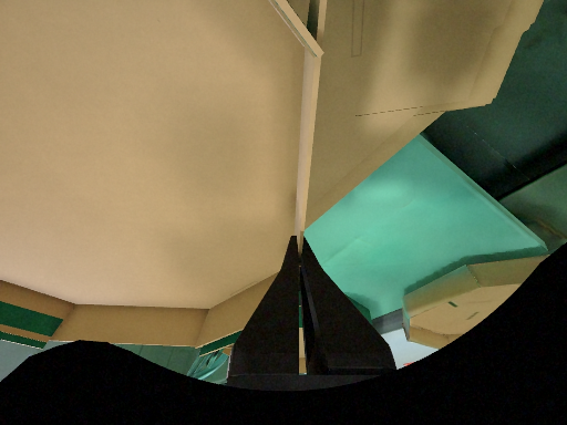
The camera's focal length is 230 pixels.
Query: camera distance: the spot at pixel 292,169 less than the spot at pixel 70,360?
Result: No
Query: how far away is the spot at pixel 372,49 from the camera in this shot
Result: I'd estimate 15.8cm.
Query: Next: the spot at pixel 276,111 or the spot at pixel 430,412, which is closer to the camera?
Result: The spot at pixel 430,412 is closer.
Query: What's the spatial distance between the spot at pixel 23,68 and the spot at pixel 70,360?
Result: I'd say 14.3cm.
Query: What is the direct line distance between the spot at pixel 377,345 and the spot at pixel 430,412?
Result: It's about 6.1cm.
